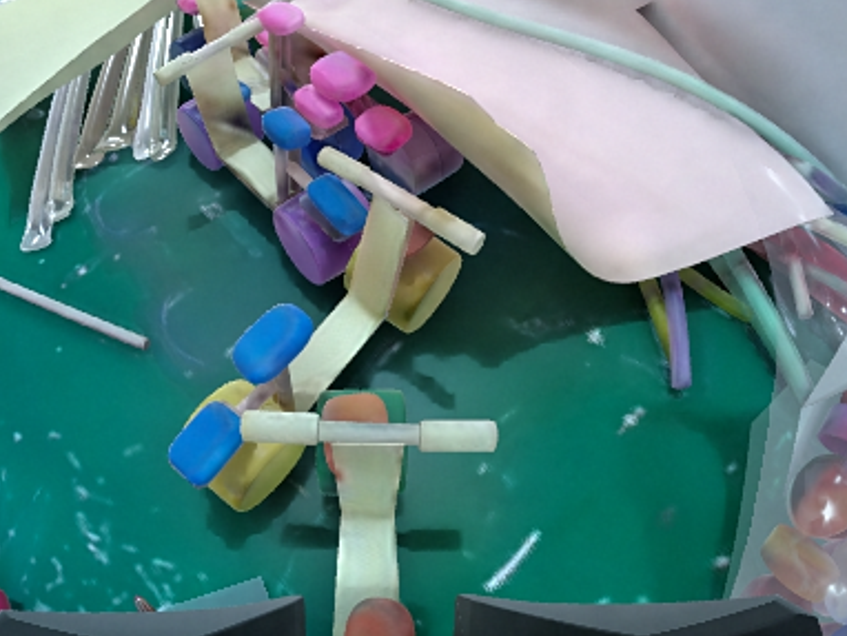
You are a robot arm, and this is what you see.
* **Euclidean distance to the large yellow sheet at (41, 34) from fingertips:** 0.360 meters
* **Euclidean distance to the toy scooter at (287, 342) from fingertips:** 0.068 meters
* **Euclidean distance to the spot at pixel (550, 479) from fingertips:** 0.090 meters
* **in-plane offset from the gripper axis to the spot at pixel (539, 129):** 0.074 meters to the right, 0.154 meters up
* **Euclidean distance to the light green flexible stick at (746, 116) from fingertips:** 0.247 meters
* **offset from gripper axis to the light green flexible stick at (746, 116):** 0.170 meters to the right, 0.161 meters up
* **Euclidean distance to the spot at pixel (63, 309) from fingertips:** 0.167 meters
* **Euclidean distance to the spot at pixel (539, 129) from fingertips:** 0.202 meters
